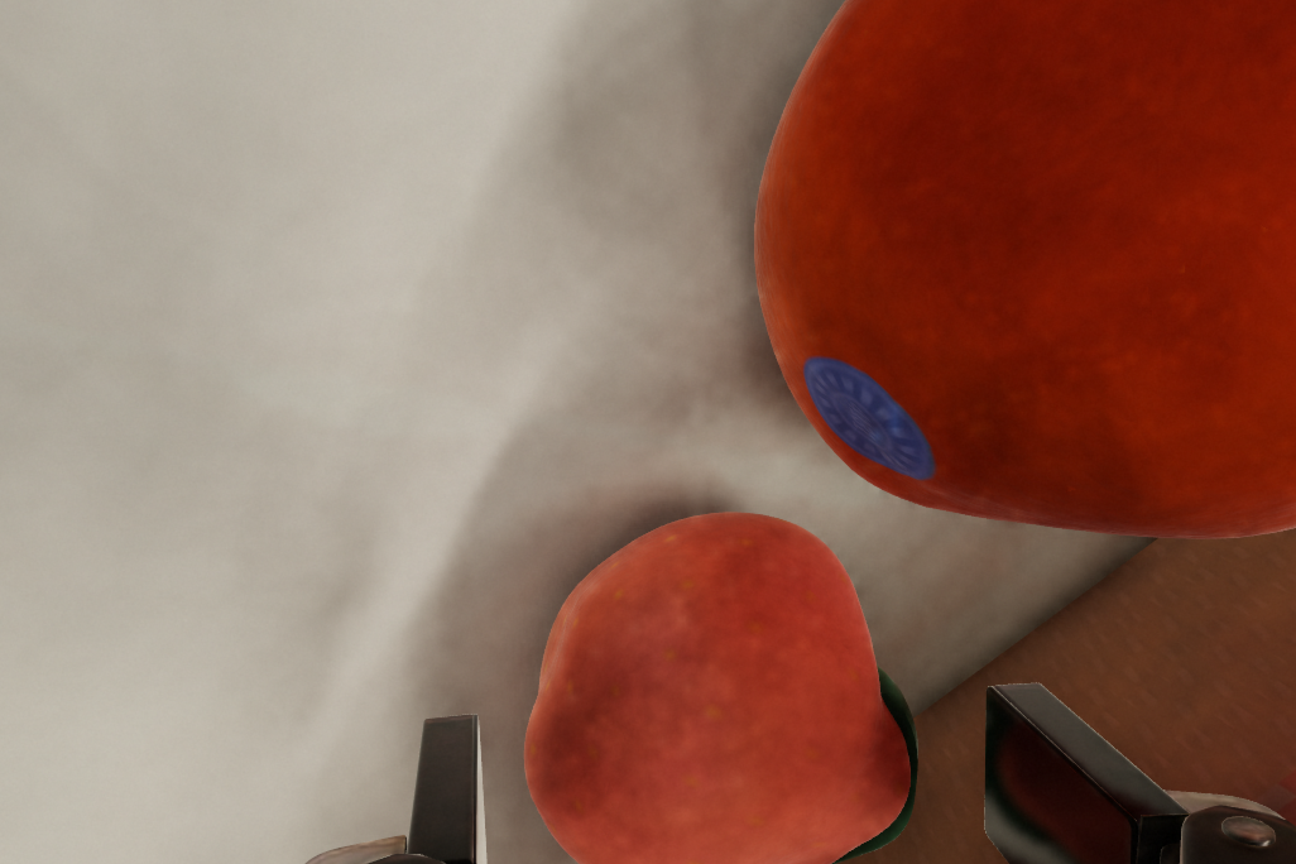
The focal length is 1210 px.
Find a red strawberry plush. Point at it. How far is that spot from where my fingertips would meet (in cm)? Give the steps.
Where the fingertips would meet: pixel (723, 747), depth ~ 16.6 cm
Red strawberry plush: pixel (668, 663), depth ~ 15.2 cm
Ahead = object depth - fingertip depth = 15.2 - 16.6 = -1.4 cm
Right of the fingertips ~ -0.9 cm
Down from the fingertips ~ -1.5 cm
Straight-line distance = sqrt(ahead**2 + right**2 + down**2) = sqrt((-1.4)**2 + (-0.9)**2 + (-1.5)**2) = 2.2 cm
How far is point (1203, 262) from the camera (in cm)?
10.6
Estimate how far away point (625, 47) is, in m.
0.157
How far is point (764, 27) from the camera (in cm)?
16.1
